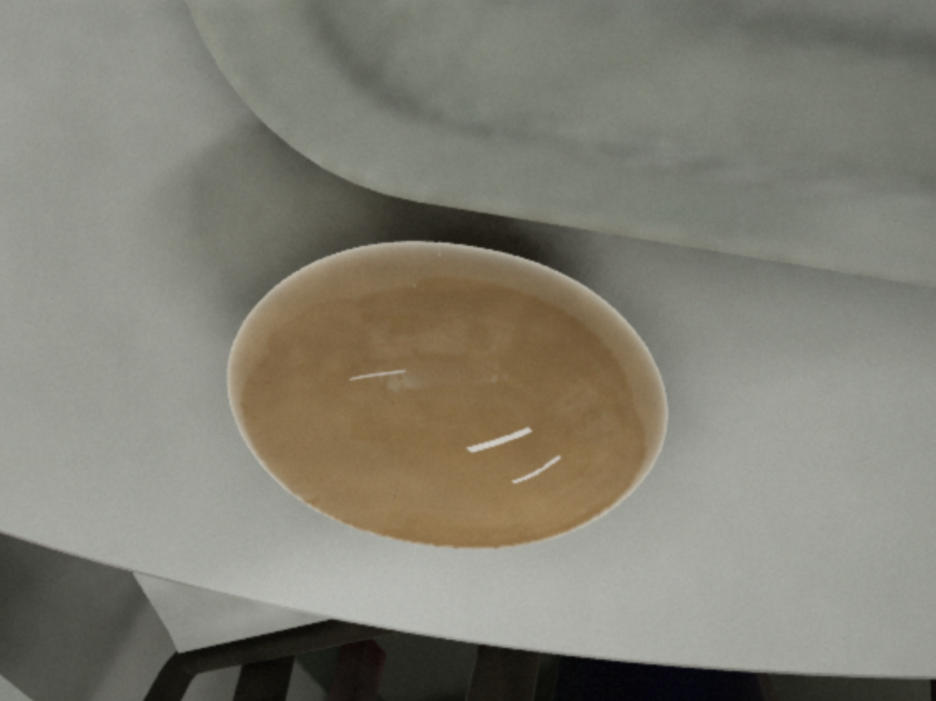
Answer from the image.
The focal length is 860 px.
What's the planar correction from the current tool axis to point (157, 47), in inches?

left by 1.7 inches / up by 1.6 inches

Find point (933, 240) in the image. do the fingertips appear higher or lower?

lower

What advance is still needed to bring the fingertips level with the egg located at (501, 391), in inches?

1.0 inches

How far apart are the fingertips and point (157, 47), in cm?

9.4 centimeters

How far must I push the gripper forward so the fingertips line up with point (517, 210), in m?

0.033 meters

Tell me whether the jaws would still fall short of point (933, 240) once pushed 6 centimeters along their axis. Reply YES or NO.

NO

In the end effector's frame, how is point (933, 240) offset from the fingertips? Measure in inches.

right by 2.1 inches / up by 1.1 inches / forward by 1.0 inches

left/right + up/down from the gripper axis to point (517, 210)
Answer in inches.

right by 0.3 inches / up by 1.1 inches

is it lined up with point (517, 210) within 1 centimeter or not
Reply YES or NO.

NO

